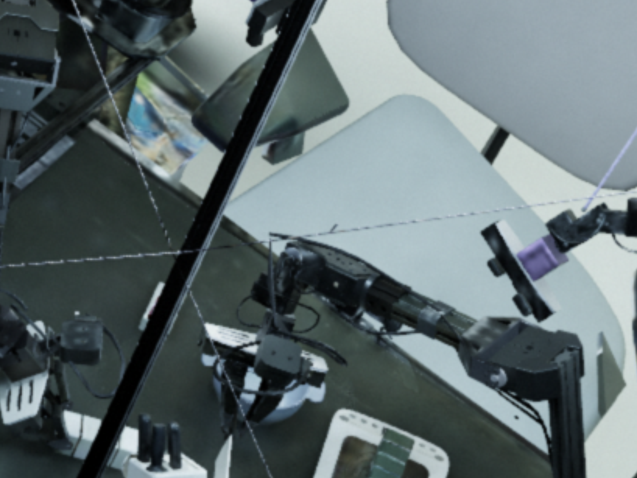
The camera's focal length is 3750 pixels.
[request] Does point (318, 470) fall at a range of less than 3.3m from the camera? Answer yes or no.
[reply] No.
[request] Does point (108, 282) fall at a range of less than 5.9m from the camera? Answer yes or no.
[reply] Yes.
[request] Does point (263, 259) fall at a range of less than 10m from the camera? Answer yes or no.
[reply] Yes.
[request] Does point (569, 210) fall at a range of less than 6m from the camera? Answer yes or no.
[reply] Yes.
